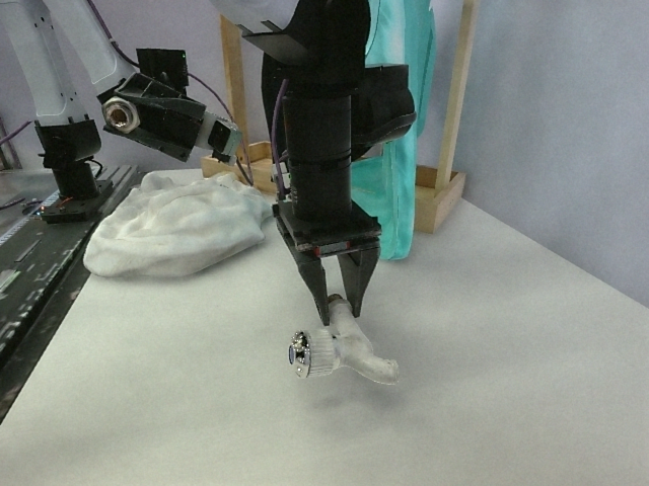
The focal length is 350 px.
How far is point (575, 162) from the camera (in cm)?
53.5
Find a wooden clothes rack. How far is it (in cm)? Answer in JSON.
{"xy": [439, 195], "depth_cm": 64.3}
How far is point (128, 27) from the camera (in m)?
0.851
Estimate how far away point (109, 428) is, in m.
0.294
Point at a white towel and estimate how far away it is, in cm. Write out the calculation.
Pixel: (216, 222)
Endpoints: (98, 225), (260, 223)
Span in the image = sqrt((260 - 98)^2 + (225 - 223)^2) = 162 px
Physical span: about 25.3 cm
Depth = focal length * physical span / span in the image = 350 * 25.3 / 162 = 54.7 cm
